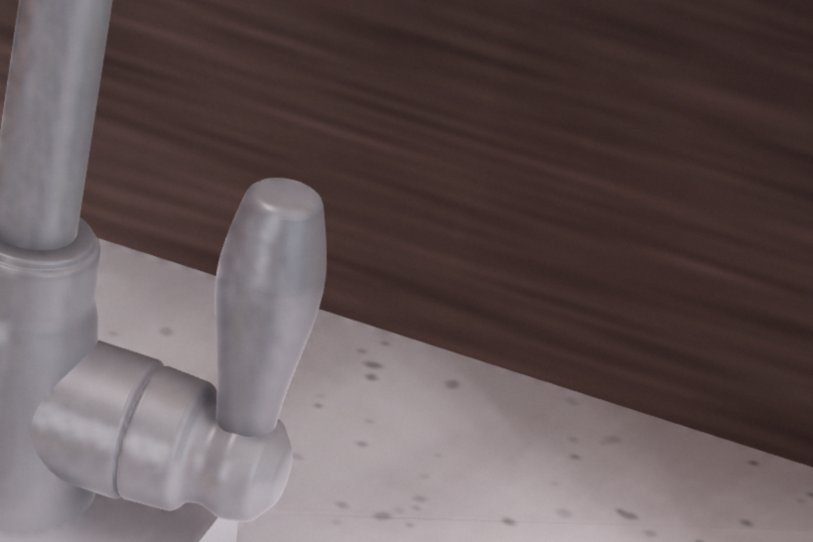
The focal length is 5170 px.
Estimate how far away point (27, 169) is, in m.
1.045
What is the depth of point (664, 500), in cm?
115.1
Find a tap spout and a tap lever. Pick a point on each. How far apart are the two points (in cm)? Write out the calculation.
Tap spout: at (39, 134), depth: about 104.1 cm
Tap lever: at (253, 275), depth: about 103.4 cm
Difference across the image: about 5.2 cm
Depth difference = 104.1 - 103.4 = 0.7 cm
Straight-line distance = sqrt(difference across the image^2 + depth difference^2) = sqrt(5.2^2 + 0.7^2) = 5.2 cm
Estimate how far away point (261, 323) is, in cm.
103.9
